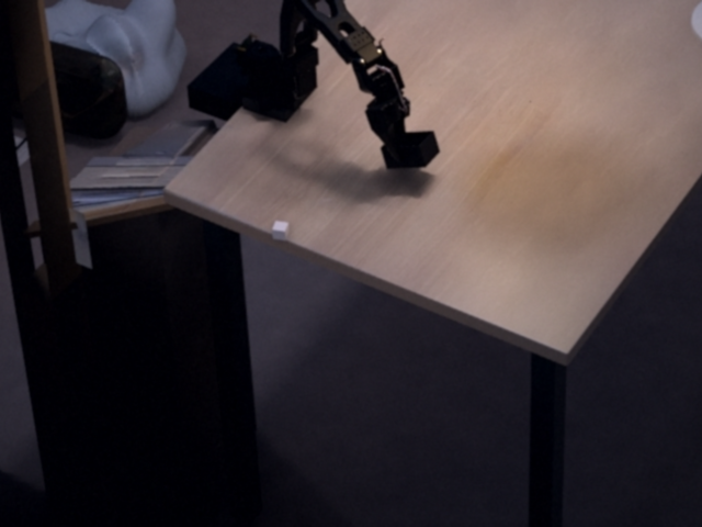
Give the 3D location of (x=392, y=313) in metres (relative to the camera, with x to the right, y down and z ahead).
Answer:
(0.076, 0.092, 4.852)

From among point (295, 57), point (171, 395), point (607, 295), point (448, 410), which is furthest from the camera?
point (448, 410)

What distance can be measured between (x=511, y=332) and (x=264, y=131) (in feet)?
1.92

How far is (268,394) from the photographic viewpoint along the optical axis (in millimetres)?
4708

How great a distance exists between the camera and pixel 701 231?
4988 mm

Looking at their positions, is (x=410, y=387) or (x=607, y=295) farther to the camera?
(x=410, y=387)

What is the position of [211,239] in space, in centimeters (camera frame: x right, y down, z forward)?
(-21.6, -3.6, 405.8)

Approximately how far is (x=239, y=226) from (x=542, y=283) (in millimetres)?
470

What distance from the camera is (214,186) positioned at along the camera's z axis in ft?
13.07

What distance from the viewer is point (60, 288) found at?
4.11 metres

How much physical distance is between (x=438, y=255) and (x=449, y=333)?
966 mm

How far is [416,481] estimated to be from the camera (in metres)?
4.54

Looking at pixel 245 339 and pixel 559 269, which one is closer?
pixel 559 269

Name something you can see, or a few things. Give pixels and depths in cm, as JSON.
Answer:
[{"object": "black box", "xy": [419, 148], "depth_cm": 391.7}]

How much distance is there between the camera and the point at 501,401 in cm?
467.5

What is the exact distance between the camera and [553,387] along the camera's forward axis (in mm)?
3818

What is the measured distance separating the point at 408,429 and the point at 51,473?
64.6 cm

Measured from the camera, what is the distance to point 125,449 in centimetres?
442.7
